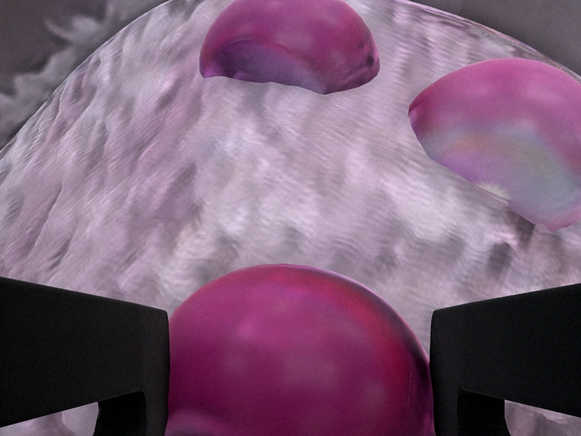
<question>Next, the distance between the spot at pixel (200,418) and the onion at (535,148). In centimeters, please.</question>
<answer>About 9.3 centimeters.</answer>
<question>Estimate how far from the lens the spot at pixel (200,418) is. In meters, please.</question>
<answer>About 0.083 meters.</answer>
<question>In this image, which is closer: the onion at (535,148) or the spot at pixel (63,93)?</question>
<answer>The onion at (535,148).</answer>
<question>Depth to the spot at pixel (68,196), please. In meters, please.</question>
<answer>About 0.153 meters.</answer>
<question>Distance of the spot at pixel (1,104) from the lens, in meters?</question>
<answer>About 0.218 meters.</answer>
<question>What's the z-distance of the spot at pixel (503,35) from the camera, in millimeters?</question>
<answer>About 206 millimeters.</answer>
